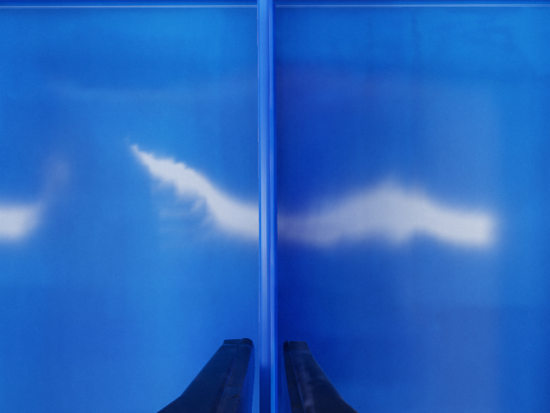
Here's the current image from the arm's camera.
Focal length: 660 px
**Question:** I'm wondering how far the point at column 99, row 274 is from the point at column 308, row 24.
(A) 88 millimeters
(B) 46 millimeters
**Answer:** A

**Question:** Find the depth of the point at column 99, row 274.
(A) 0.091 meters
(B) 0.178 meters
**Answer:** B

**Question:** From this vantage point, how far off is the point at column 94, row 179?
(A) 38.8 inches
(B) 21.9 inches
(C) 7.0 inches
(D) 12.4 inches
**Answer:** C

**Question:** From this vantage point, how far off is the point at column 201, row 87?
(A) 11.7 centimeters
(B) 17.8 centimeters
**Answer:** B

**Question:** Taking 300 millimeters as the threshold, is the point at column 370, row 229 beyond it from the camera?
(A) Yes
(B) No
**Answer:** B

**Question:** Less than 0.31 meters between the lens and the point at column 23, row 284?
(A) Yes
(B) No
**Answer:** A

